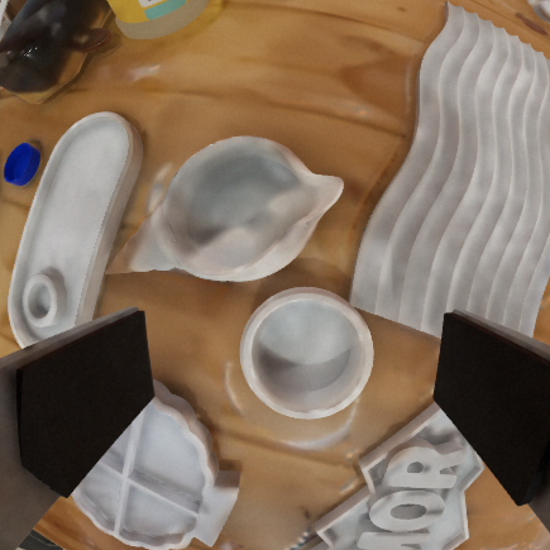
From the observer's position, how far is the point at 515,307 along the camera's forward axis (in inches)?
5.71

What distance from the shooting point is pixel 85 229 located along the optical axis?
0.168 metres

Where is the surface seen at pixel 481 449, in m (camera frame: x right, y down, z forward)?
(0.047, 0.039, 0.055)

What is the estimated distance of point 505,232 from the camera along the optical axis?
0.149 m

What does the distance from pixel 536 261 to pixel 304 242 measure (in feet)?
0.455

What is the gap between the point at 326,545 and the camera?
140 mm

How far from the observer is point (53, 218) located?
0.171 m

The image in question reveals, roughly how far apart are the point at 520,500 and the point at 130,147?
0.691 ft

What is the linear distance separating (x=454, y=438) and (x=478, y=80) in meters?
0.224

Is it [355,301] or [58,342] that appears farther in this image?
[355,301]

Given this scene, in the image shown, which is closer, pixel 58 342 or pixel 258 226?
pixel 58 342

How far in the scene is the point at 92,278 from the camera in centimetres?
15.9

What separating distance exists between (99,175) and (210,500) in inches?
7.67

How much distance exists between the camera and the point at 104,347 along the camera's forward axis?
0.068 meters

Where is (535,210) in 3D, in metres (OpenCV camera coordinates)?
(0.155, -0.044, 0.148)

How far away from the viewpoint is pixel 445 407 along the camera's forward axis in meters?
0.077
